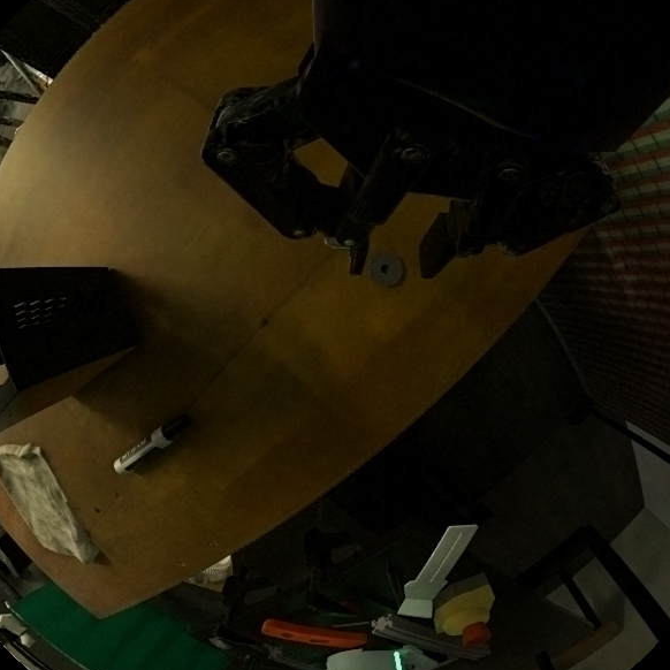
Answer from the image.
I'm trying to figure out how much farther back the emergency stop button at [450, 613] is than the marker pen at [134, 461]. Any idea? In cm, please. 4.7 cm
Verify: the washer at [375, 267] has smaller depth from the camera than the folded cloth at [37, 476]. yep
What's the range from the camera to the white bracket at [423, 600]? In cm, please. 32.8 cm
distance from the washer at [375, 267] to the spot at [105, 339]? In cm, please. 21.3 cm
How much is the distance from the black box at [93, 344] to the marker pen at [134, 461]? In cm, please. 13.2 cm
